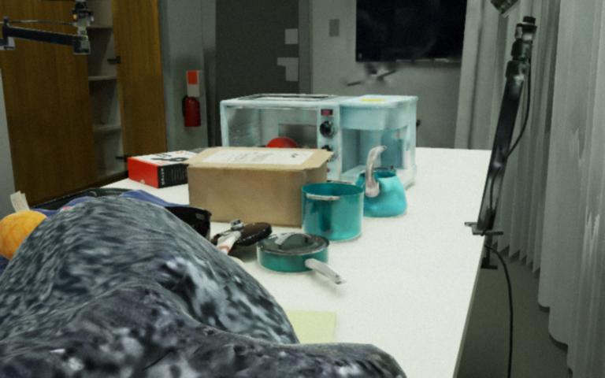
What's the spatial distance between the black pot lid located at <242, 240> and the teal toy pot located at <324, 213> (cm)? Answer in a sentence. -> The actual distance between the black pot lid located at <242, 240> and the teal toy pot located at <324, 213> is close to 16.2 centimetres.
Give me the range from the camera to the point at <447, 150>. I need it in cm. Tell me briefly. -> The depth of the point at <447, 150> is 195.4 centimetres.
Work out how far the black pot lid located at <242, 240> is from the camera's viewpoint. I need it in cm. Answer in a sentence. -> The black pot lid located at <242, 240> is at a depth of 94.6 centimetres.
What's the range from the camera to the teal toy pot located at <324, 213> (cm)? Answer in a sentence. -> The teal toy pot located at <324, 213> has a depth from the camera of 103.6 centimetres.
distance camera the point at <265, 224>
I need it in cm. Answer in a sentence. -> The camera sees the point at <265, 224> at a depth of 100.9 centimetres.
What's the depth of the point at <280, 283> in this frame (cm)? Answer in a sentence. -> From the lens, the point at <280, 283> is about 87.2 centimetres away.
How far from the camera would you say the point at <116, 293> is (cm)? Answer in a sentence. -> The picture puts the point at <116, 293> at a depth of 41.7 centimetres.
